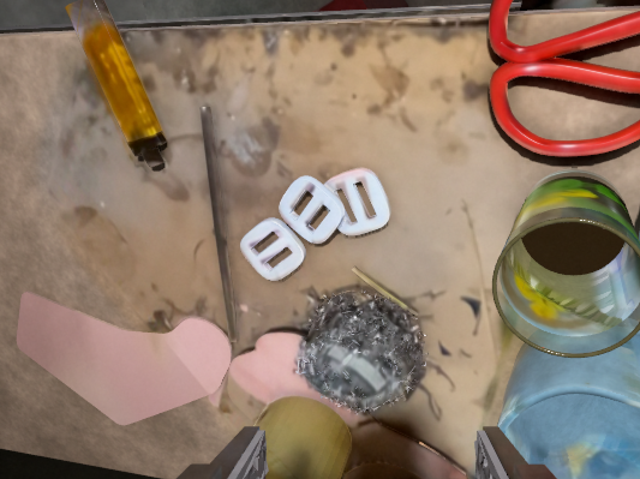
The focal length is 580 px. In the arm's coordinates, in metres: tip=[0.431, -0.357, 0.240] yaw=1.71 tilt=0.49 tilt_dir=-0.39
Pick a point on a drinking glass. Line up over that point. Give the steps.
Drinking glass: at (570, 277)
Going straight down, the gripper lands at: (465, 208)
Error right in the image ≈ 0.063 m
Error up in the image ≈ -0.025 m
Image right, in the arm's axes = (cos(yaw), sin(yaw)) = (cos(1.71), sin(1.71)) = (-0.139, 0.990)
Image up, in the arm's axes = (-sin(yaw), cos(yaw)) = (-0.990, -0.139)
Move = error right × image right + error up × image up = 0.063 × (-0.139, 0.990) + (-0.025) × (-0.990, -0.139) = (0.016, 0.066) m
New position = tip + move = (0.431, -0.357) + (0.016, 0.066) = (0.447, -0.291) m
Distance to move = √(0.016² + 0.066²) = 0.068 m
Lined up before moving (within 0.02 m)? 0.068 ≥ 0.02, so no
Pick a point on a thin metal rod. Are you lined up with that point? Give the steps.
Thin metal rod: at (227, 299)
Going straight down, the gripper lands at: (465, 208)
Error right in the image ≈ -0.161 m
Error up in the image ≈ -0.081 m
Image right, in the arm's axes = (cos(yaw), sin(yaw)) = (cos(1.71), sin(1.71)) = (-0.139, 0.990)
Image up, in the arm's axes = (-sin(yaw), cos(yaw)) = (-0.990, -0.139)
Move = error right × image right + error up × image up = -0.161 × (-0.139, 0.990) + (-0.081) × (-0.990, -0.139) = (0.103, -0.148) m
New position = tip + move = (0.431, -0.357) + (0.103, -0.148) = (0.534, -0.505) m
Distance to move = √(0.103² + (-0.148)²) = 0.180 m
Lined up (within 0.02 m)? 0.180 ≥ 0.02, so no
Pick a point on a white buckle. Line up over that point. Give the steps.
White buckle: at (316, 205)
Going straight down, the gripper lands at: (465, 208)
Error right in the image ≈ -0.089 m
Error up in the image ≈ -0.003 m
Image right, in the arm's axes = (cos(yaw), sin(yaw)) = (cos(1.71), sin(1.71)) = (-0.139, 0.990)
Image up, in the arm's axes = (-sin(yaw), cos(yaw)) = (-0.990, -0.139)
Move = error right × image right + error up × image up = -0.089 × (-0.139, 0.990) + (-0.003) × (-0.990, -0.139) = (0.015, -0.088) m
New position = tip + move = (0.431, -0.357) + (0.015, -0.088) = (0.446, -0.445) m
Distance to move = √(0.015² + (-0.088)²) = 0.089 m
Lined up before moving (within 0.02 m)? 0.089 ≥ 0.02, so no
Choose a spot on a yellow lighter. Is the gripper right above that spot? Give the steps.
Yellow lighter: at (109, 66)
Going straight down, the gripper lands at: (465, 208)
Error right in the image ≈ -0.217 m
Error up in the image ≈ 0.076 m
Image right, in the arm's axes = (cos(yaw), sin(yaw)) = (cos(1.71), sin(1.71)) = (-0.139, 0.990)
Image up, in the arm's axes = (-sin(yaw), cos(yaw)) = (-0.990, -0.139)
Move = error right × image right + error up × image up = -0.217 × (-0.139, 0.990) + 0.076 × (-0.990, -0.139) = (-0.045, -0.225) m
New position = tip + move = (0.431, -0.357) + (-0.045, -0.225) = (0.386, -0.582) m
Distance to move = √((-0.045)² + (-0.225)²) = 0.229 m
Lined up (within 0.02 m)? 0.229 ≥ 0.02, so no
